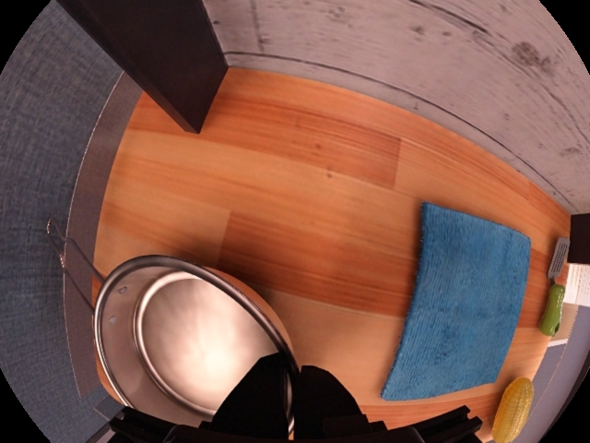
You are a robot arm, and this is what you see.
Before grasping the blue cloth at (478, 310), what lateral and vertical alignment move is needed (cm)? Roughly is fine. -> Right 11 cm; up 1 cm
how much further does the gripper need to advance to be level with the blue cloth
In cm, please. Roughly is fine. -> 2 cm
